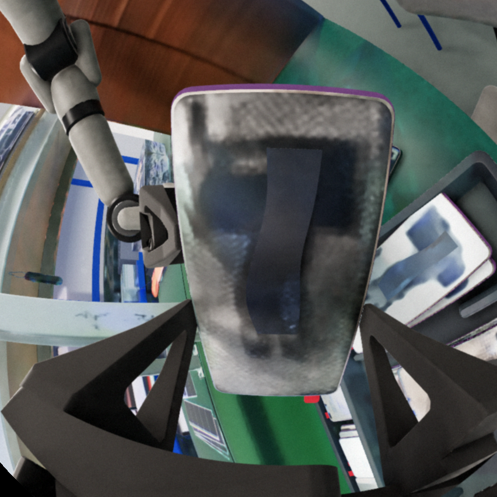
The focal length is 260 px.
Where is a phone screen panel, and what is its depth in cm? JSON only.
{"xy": [289, 223], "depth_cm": 8.9}
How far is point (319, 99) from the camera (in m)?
0.076
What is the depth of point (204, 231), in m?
0.091
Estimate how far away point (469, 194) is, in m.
0.195
